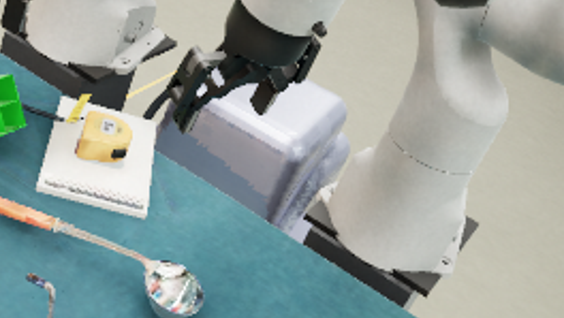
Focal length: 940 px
Input: How far away does the green toy block at 3,112 sit from the point where this was shot? [inches]
Output: Close to 41.3 in.
Input: I'd like the distance from the camera to the ladle at 182,299. [inches]
Output: It's about 37.2 in away.
Input: What is the Euclidean distance between the spot at 84,293 and the ladle at 182,299? [inches]
Output: Approximately 3.9 in.
Input: Compute the depth of the spot at 84,293 in camera coordinates. [inches]
Output: Looks like 35.9 in.
Input: From this vantage point, how far off is the yellow tape measure at 103,139? [inches]
Output: Close to 41.7 in.
Input: Depth estimate for the spot at 468,129, please. [inches]
Output: Depth: 41.1 in.
